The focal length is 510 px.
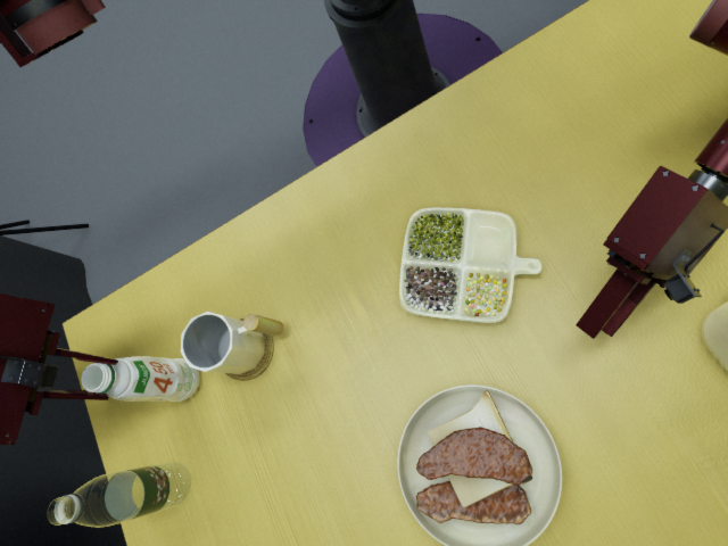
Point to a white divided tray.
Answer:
(496, 228)

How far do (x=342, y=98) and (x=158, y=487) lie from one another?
3.412ft

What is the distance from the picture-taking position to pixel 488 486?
25.88 inches

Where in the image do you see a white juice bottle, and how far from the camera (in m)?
[152, 372], 0.708 m

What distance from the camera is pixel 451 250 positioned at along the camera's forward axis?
0.753 m

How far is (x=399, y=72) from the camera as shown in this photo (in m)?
1.051

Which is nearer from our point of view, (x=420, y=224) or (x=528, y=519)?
(x=528, y=519)

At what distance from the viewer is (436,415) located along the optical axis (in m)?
0.718

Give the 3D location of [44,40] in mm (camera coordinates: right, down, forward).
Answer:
(-362, -264, 581)

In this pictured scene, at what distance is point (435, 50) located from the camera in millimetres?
1337

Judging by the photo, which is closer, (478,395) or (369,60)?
(478,395)

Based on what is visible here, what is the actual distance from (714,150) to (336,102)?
41.27 inches

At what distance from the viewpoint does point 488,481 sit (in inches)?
25.95

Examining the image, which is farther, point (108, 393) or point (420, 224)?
point (420, 224)

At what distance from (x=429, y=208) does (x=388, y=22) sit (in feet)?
1.258

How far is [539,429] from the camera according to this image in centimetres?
67.2

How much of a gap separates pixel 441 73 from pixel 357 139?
270 millimetres

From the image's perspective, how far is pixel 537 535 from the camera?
62.9 cm

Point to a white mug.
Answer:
(232, 345)

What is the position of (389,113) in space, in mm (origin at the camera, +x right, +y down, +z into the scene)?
(59, -370, 1185)

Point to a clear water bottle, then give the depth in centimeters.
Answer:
[112, 495], 63.2 centimeters
